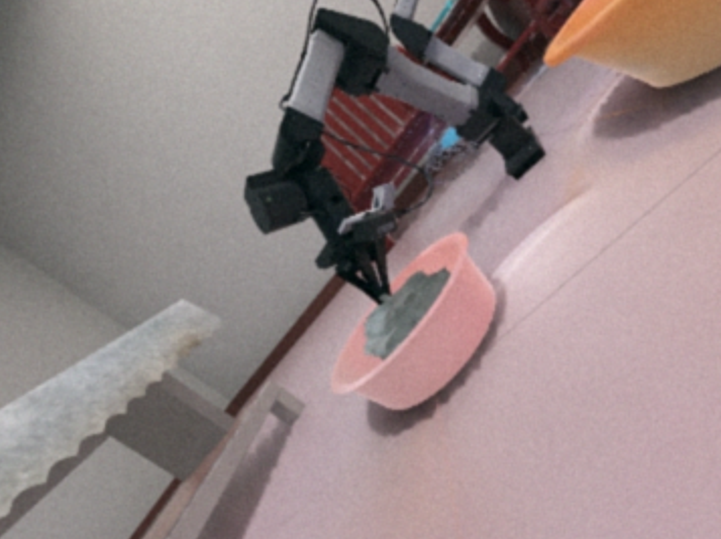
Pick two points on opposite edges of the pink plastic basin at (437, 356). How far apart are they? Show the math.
Real size: about 20.6 cm
Opposite edges: (366, 397), (476, 265)
Size in the image = sqrt((476 - 366)^2 + (397 - 265)^2) = 172 px
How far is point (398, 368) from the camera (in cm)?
36.7
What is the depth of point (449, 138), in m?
1.332
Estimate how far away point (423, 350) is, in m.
0.360
